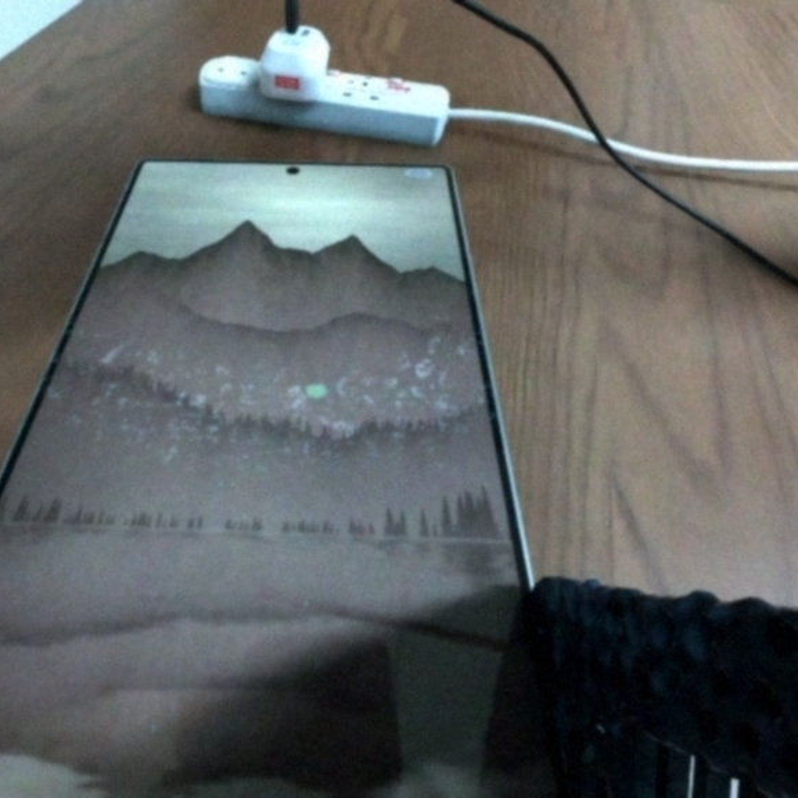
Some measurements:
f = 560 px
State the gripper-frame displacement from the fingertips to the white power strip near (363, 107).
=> right: 46 millimeters; up: 223 millimeters; forward: 387 millimeters
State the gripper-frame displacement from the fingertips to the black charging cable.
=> right: 94 millimeters; up: 216 millimeters; forward: 245 millimeters
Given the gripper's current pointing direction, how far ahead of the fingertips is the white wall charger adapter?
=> approximately 363 millimeters
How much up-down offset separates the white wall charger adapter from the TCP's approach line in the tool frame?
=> up: 249 millimeters
